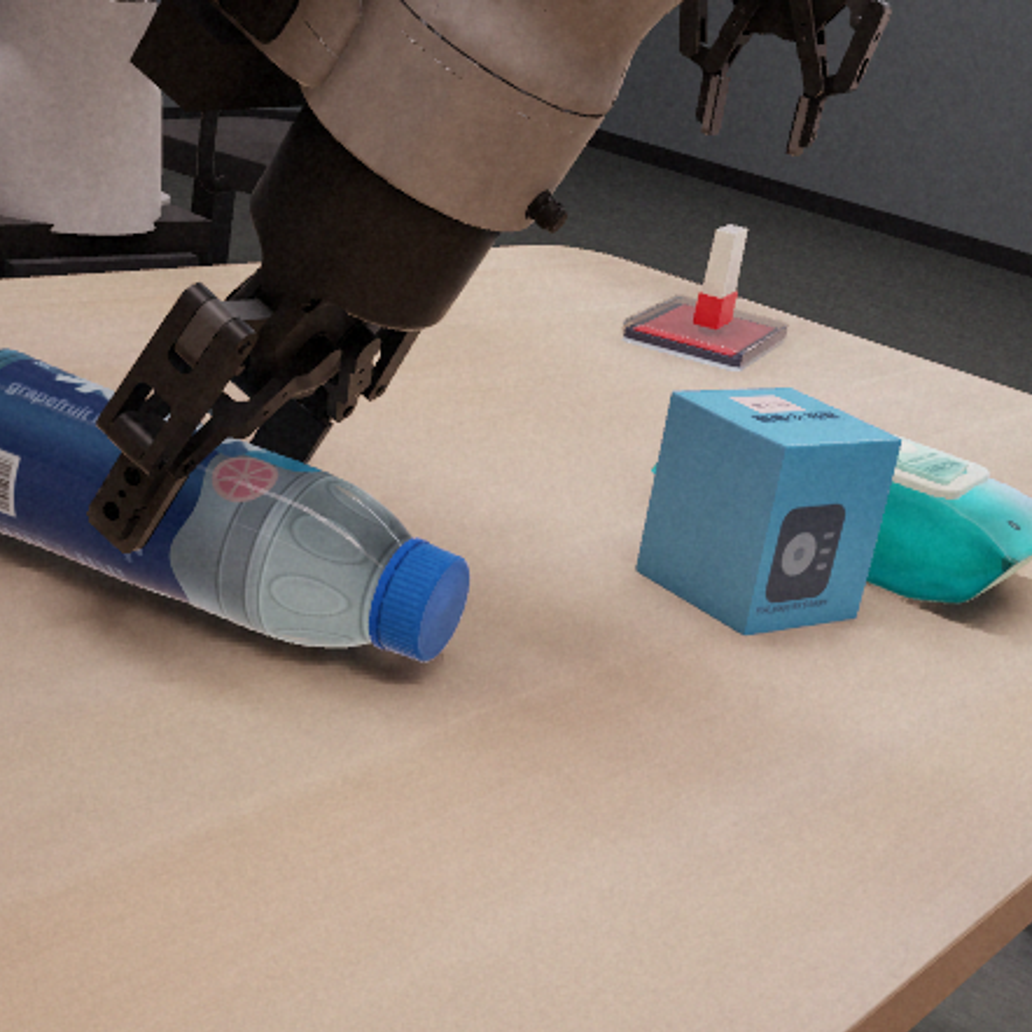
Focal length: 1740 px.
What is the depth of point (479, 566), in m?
0.73
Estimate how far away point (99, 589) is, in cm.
63.5
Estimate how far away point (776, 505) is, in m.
0.69
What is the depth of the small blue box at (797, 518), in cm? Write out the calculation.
Physical size ≈ 9.7 cm
Opposite edges: (654, 483), (877, 538)
Size in the image = √((877 − 654)² + (538 − 483)²) = 230 px
Distance = focal length × physical size / size in the image = 1740 × 9.7 / 230 = 73.4 cm
